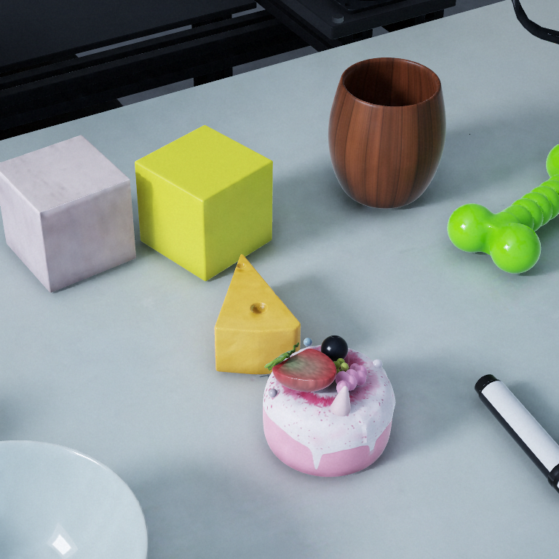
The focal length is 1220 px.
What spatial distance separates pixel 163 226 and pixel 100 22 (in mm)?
367

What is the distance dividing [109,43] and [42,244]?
36.6cm

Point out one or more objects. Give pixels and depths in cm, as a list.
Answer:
- cheese wedge [250, 321]: 66.2 cm
- pink toy cake [342, 426]: 60.0 cm
- green toy bone [509, 231]: 73.3 cm
- yellow cube [229, 209]: 72.4 cm
- brown wooden cup [405, 110]: 74.5 cm
- pale pinkish-grey cube [60, 225]: 70.5 cm

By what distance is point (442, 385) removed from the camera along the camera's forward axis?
26.47 inches

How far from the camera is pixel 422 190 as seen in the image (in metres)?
0.79

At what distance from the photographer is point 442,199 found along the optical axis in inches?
31.89

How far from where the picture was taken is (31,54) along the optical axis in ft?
3.29

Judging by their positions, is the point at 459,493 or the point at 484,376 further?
the point at 484,376

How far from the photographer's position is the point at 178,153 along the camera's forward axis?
74.0 cm

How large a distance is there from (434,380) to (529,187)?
206 millimetres

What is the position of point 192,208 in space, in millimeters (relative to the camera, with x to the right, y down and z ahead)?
(-51, -41, 712)

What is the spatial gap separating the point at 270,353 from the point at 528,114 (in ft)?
1.11

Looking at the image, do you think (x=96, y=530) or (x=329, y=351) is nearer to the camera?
(x=96, y=530)

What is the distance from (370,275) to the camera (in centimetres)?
74.7

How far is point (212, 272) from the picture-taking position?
2.425 ft

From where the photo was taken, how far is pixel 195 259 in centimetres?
73.5

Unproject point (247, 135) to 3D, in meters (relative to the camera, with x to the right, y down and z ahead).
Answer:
(-0.023, -0.102, 0.869)

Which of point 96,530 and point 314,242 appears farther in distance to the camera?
point 314,242
